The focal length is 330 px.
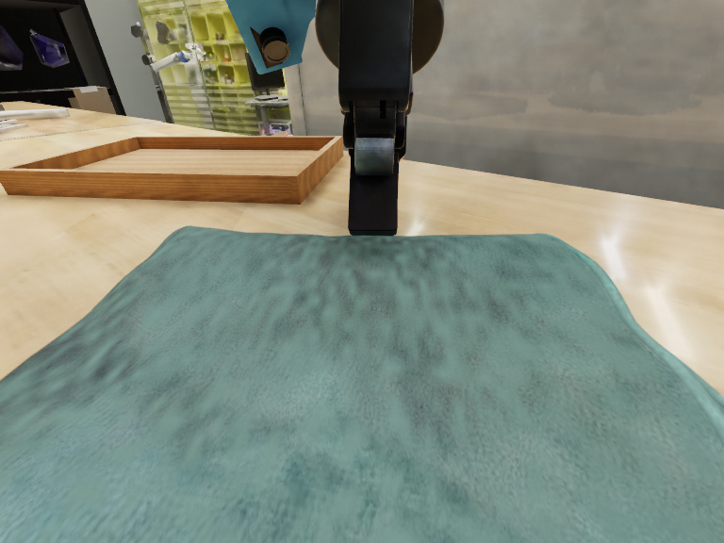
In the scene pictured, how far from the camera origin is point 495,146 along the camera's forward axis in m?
0.48

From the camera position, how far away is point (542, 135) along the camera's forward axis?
43.9 cm

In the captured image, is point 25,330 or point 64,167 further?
point 64,167

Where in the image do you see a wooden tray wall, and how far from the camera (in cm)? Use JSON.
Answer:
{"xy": [174, 142], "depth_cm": 46.8}

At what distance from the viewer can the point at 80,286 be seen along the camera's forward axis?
186 millimetres

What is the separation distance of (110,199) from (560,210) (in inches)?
15.91

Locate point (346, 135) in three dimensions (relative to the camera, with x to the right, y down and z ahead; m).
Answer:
(-0.007, -0.060, 0.144)

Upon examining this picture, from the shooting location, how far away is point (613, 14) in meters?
0.35

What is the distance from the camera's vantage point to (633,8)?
0.34m

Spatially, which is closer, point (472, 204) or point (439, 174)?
point (472, 204)

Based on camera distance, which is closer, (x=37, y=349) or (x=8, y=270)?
(x=37, y=349)

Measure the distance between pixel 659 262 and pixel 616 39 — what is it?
31.5 cm

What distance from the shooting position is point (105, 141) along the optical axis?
1.931ft

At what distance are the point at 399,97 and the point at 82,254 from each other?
22.9 cm

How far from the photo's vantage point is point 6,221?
274mm

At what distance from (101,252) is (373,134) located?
20.5cm

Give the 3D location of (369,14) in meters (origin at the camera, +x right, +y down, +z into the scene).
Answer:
(0.003, -0.095, 0.121)

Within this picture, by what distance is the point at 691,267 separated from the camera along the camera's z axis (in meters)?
0.19
